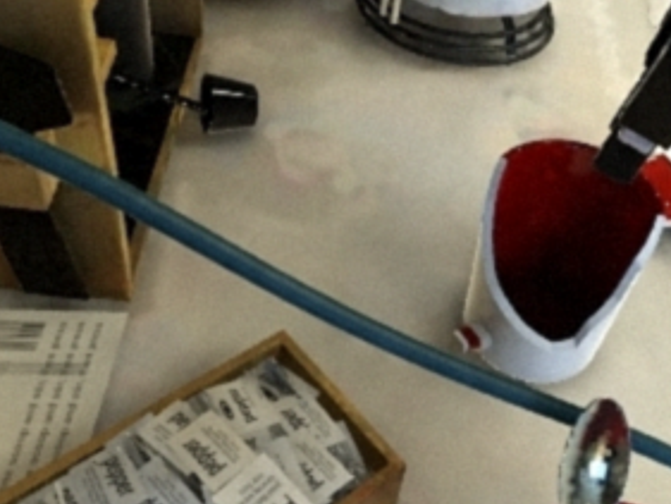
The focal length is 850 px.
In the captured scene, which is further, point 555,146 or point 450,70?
point 450,70

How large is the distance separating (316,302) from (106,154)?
0.531 feet

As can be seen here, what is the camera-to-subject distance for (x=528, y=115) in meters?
0.630

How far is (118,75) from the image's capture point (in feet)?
1.741

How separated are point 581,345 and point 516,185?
0.093 m

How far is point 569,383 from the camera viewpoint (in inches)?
18.31

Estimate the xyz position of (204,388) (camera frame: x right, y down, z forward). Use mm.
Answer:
(-56, 61, 383)

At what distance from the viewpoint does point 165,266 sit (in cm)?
50.0

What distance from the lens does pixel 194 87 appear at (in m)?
0.615

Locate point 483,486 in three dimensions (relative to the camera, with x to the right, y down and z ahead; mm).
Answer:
(76, 118, 418)

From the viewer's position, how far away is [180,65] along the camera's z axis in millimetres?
610

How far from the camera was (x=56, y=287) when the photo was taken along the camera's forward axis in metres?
0.460

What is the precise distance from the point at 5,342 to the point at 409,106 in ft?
1.048

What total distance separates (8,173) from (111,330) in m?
0.118

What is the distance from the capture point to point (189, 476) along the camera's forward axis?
34.8cm
